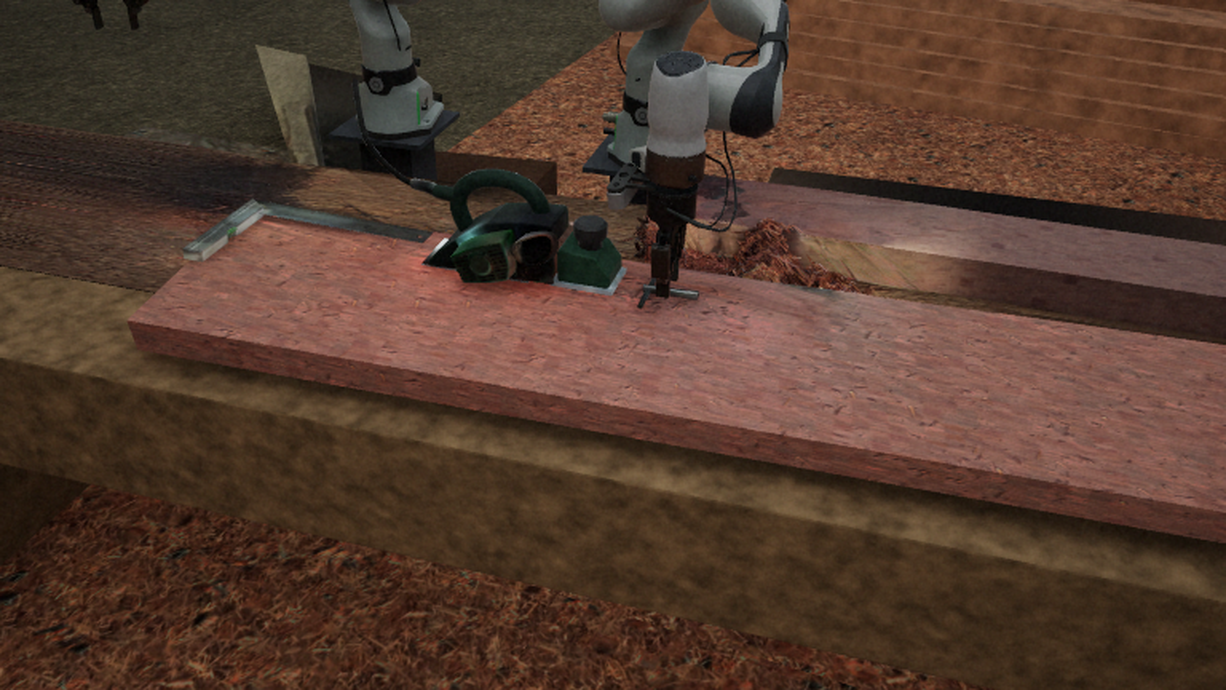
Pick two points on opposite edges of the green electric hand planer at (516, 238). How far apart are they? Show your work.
Real span ≈ 16.9 cm
Edges: (513, 280), (523, 175)
Apparent span = √((523 - 513)² + (280 - 175)²) = 105 px
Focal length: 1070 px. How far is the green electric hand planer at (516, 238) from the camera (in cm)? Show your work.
Depth = focal length × real span / apparent span = 1070 × 16.9 / 105 = 172.2 cm
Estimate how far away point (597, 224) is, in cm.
168.0
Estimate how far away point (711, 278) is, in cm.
175.9
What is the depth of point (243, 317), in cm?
162.3
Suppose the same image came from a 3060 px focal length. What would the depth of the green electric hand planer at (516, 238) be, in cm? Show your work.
Depth = focal length × real span / apparent span = 3060 × 16.9 / 105 = 492.5 cm
